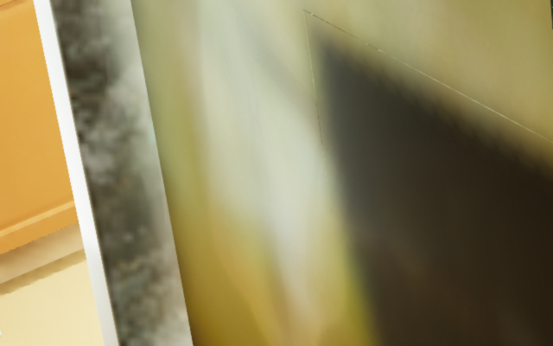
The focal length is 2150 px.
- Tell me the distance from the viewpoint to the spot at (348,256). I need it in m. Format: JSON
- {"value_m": 2.8}
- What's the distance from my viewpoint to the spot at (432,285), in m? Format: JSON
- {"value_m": 2.7}
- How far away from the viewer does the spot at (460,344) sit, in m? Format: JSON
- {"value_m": 2.7}
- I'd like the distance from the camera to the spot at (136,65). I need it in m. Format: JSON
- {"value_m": 3.2}
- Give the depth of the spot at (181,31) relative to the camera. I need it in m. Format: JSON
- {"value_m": 3.0}
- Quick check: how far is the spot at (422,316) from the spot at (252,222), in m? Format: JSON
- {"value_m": 0.4}
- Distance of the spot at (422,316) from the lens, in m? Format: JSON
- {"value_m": 2.7}
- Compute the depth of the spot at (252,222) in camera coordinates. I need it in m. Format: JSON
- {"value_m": 3.1}
